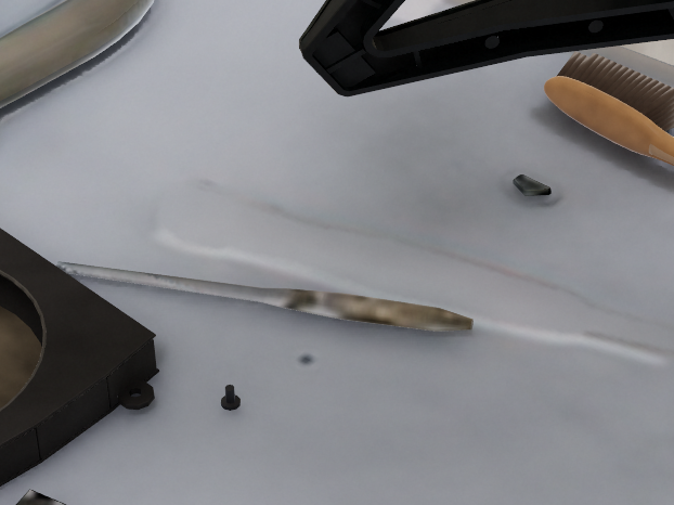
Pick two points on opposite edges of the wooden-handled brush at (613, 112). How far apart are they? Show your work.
Real size: about 1.8 cm
Edge pixels: (603, 137), (632, 70)
Apparent size = sqrt((632 - 603)^2 + (137 - 70)^2) = 73 px
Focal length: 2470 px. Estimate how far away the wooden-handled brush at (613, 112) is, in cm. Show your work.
Depth = focal length * real size / apparent size = 2470 * 1.8 / 73 = 60.9 cm
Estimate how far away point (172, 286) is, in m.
0.54
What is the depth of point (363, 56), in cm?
45.0
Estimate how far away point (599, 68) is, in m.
0.58
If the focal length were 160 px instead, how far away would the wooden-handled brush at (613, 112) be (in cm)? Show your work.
Depth = focal length * real size / apparent size = 160 * 1.8 / 73 = 3.9 cm
